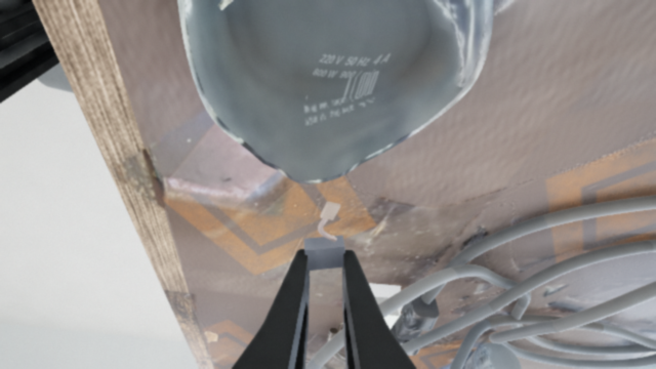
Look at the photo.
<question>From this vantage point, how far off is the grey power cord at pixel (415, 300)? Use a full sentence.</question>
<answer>In camera coordinates, the grey power cord at pixel (415, 300) has a depth of 27.8 cm.</answer>
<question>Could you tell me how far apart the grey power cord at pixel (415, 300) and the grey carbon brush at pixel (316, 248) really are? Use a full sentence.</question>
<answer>The grey power cord at pixel (415, 300) and the grey carbon brush at pixel (316, 248) sit about 20.8 cm from each other.</answer>
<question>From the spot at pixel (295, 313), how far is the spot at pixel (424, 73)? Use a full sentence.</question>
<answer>The vector from the spot at pixel (295, 313) to the spot at pixel (424, 73) has a length of 10.3 cm.</answer>
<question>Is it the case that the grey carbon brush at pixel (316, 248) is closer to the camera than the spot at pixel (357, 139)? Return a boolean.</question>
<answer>true</answer>
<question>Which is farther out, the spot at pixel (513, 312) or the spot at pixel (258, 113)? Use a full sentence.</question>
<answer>Of the spot at pixel (513, 312) and the spot at pixel (258, 113), the one farther from the camera is the spot at pixel (513, 312).</answer>
